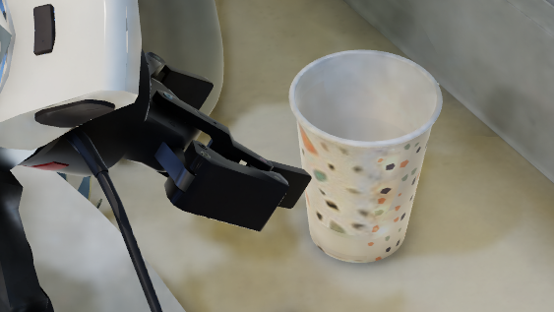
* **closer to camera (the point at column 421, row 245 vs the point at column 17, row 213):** point at column 17, row 213
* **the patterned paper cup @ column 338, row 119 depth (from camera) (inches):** 32
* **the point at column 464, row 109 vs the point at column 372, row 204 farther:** point at column 464, row 109
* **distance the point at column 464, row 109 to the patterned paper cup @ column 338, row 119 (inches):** 6
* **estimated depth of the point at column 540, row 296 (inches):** 31
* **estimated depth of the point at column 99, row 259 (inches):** 30
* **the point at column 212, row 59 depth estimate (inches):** 34
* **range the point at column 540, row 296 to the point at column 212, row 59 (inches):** 10
